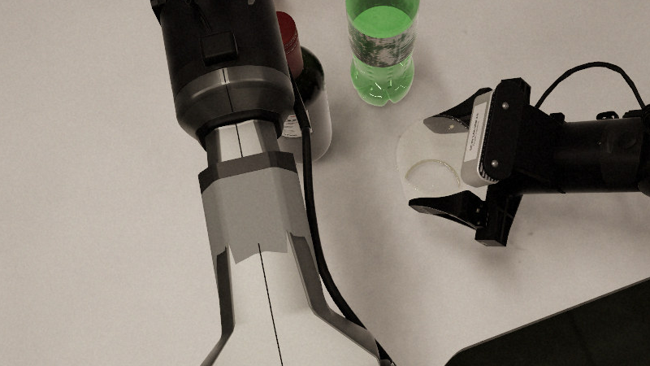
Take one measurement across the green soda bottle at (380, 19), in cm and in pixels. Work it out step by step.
Real span: about 6.0 cm
Edges: (347, 19), (418, 19)
Apparent span = 418 - 347 = 71 px
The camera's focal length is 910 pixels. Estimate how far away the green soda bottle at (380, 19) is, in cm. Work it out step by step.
Depth = focal length * real span / apparent span = 910 * 6.0 / 71 = 76.9 cm
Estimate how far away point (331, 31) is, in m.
0.94
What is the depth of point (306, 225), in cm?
40.0
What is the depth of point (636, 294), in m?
1.56
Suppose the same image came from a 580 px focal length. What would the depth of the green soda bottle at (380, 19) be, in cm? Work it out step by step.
Depth = focal length * real span / apparent span = 580 * 6.0 / 71 = 49.0 cm
